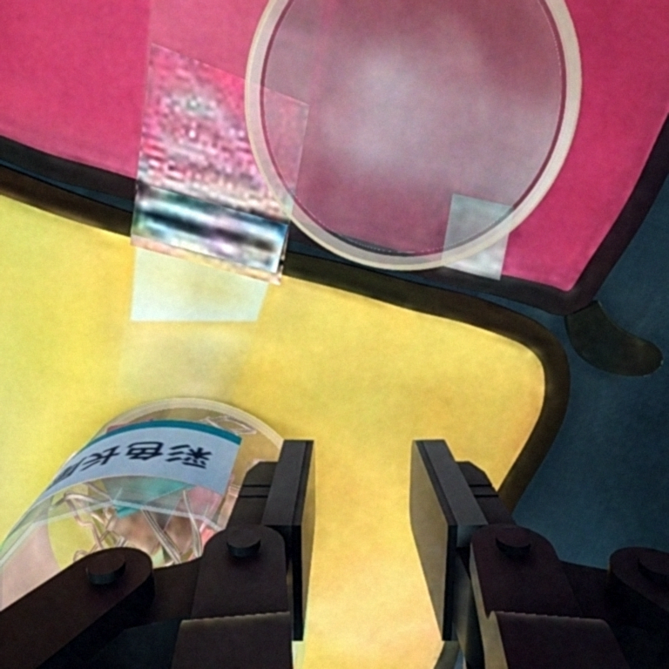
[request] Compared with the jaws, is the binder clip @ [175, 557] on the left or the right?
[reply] left
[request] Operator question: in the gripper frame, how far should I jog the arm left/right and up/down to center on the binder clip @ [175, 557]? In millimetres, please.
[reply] 60 left; 55 down
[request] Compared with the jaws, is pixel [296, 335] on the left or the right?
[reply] left
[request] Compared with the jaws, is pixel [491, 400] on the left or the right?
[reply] right
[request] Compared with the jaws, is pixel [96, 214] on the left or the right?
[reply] left
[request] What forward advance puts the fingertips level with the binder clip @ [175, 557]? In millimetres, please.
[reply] 56
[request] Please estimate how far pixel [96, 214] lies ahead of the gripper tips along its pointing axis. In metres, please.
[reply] 0.08
